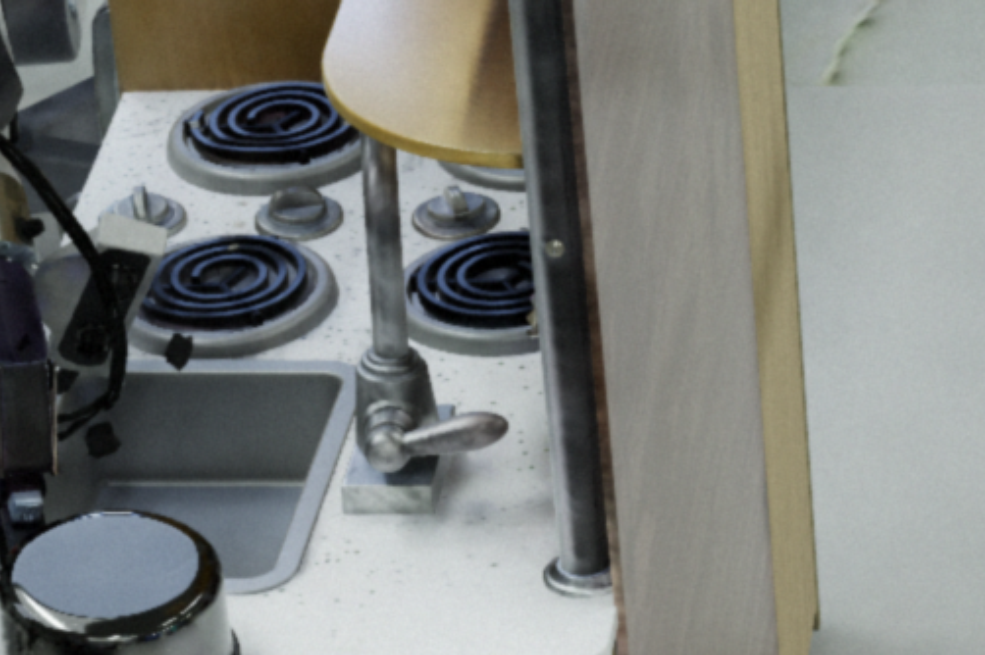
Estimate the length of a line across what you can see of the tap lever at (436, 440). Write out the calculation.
True size ≈ 7.2 cm
Edge pixels: (364, 440), (497, 440)
Size in pixels = 497 − 364 = 133 px
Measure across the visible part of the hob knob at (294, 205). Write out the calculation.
True size ≈ 3.5 cm
Edge pixels: (269, 205), (327, 205)
Size in pixels = 327 − 269 = 58 px
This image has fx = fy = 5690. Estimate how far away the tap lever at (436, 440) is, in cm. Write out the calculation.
Distance from the camera = focal length × true size / size in pixels = 5690 × 7.2 / 133 = 308.0 cm
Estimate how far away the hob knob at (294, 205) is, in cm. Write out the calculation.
Distance from the camera = focal length × true size / size in pixels = 5690 × 3.5 / 58 = 343.4 cm
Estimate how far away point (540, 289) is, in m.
2.926
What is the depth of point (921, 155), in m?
4.651
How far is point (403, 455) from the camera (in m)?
3.066
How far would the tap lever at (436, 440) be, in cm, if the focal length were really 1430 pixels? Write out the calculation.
Distance from the camera = focal length × true size / size in pixels = 1430 × 7.2 / 133 = 77.4 cm
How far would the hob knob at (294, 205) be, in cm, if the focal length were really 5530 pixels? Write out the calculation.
Distance from the camera = focal length × true size / size in pixels = 5530 × 3.5 / 58 = 333.7 cm
